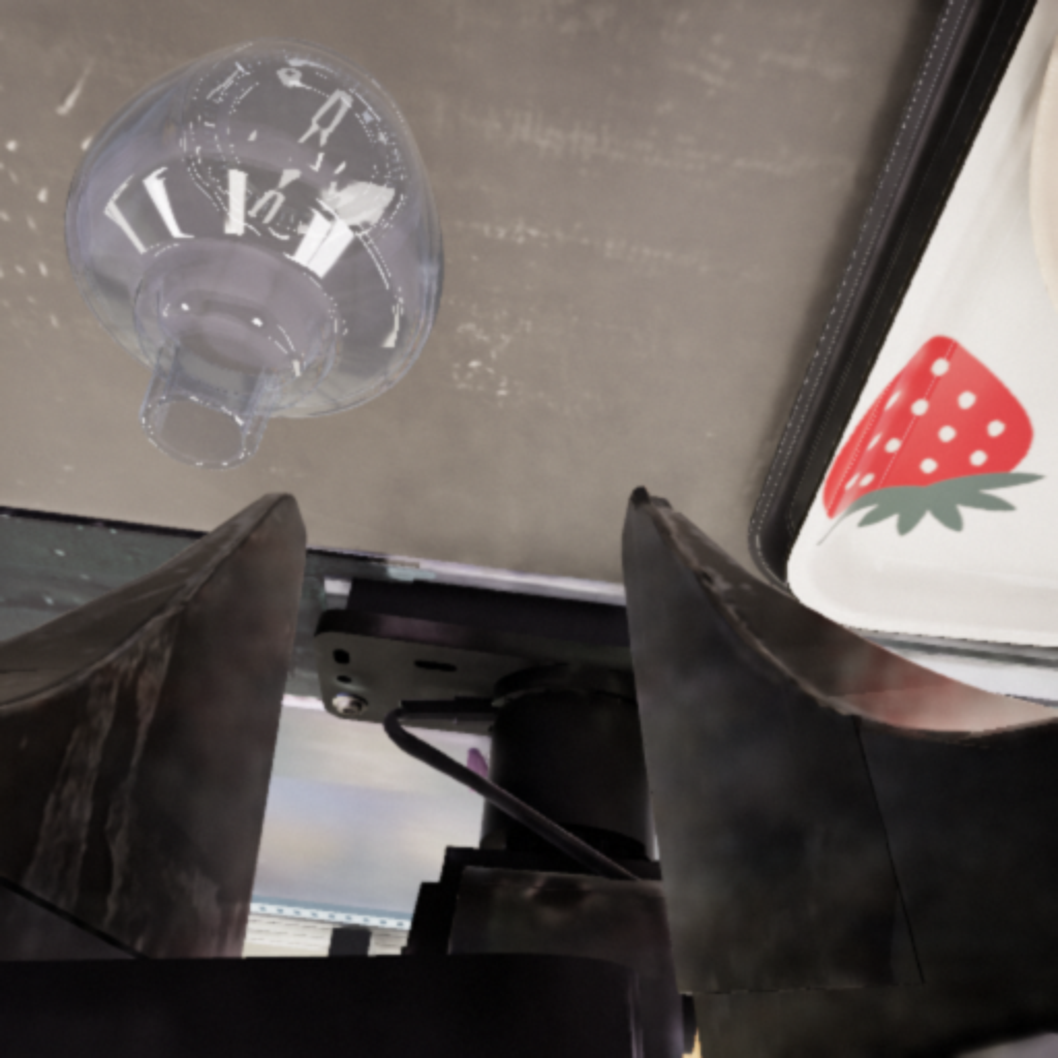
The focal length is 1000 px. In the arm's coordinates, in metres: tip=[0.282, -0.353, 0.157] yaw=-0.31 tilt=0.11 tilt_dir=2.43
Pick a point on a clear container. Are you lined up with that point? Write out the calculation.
Clear container: at (238, 170)
Spot straight below the gripper: (527, 65)
Gap right in the picture ≈ -0.046 m
Gap up in the picture ≈ 0.008 m, ignoring height (the point only appears below the landing spot because of the viewpoint)
Picture right, in the arm's axes = (cos(yaw), sin(yaw)) = (cos(-0.31), sin(-0.31)) = (0.952, -0.305)
Picture up, in the arm's axes = (-sin(yaw), cos(yaw)) = (0.305, 0.952)
Move = gap right · picture right + gap up · picture up = -0.046 · (0.952, -0.305) + 0.008 · (0.305, 0.952) = (-0.041, 0.022) m
Goal = tip + move = (0.282, -0.353) + (-0.041, 0.022) = (0.241, -0.331) m
Distance to move = √((-0.041)² + 0.022²) = 0.047 m
Lined up (within 0.02 m)? 0.047 ≥ 0.02, so no
